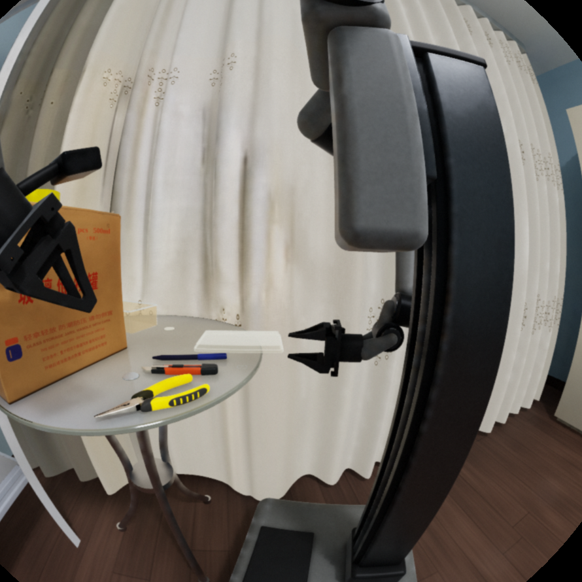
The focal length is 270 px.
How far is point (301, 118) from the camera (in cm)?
43.8
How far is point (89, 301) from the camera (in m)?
0.197
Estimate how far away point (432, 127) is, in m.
0.231
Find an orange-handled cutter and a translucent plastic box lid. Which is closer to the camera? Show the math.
Orange-handled cutter: pixel (205, 370), depth ≈ 38.8 cm
Translucent plastic box lid: pixel (264, 341), depth ≈ 52.3 cm
Depths: 38.8 < 52.3
Closer: orange-handled cutter
